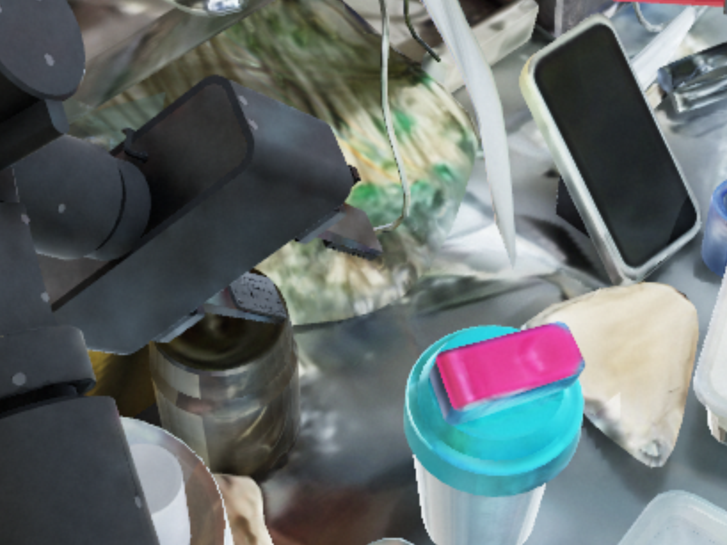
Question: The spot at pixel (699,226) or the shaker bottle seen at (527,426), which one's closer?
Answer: The shaker bottle seen at (527,426)

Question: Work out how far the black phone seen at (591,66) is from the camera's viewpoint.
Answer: 45.7in

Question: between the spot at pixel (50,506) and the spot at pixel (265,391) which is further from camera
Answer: The spot at pixel (265,391)

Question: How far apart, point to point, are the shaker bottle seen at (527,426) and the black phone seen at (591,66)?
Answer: 11.5in

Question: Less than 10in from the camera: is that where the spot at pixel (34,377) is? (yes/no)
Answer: No

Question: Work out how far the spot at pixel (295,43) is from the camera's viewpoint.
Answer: 49.9in

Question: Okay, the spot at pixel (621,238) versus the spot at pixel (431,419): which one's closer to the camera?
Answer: The spot at pixel (431,419)

